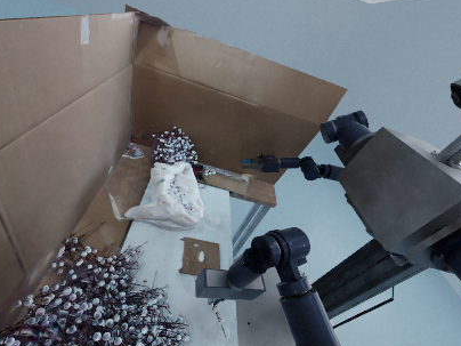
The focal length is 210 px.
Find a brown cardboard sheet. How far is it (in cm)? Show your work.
Pixel: (194, 259)
Endpoints: (182, 256), (220, 257)
Apparent span = sqrt((220 - 182)^2 + (257 - 256)^2) = 38 px
True span: about 14.6 cm
Depth = focal length * true span / apparent span = 210 * 14.6 / 38 = 80.7 cm
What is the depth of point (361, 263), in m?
0.875
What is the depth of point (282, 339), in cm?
98.4
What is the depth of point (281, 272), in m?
0.433
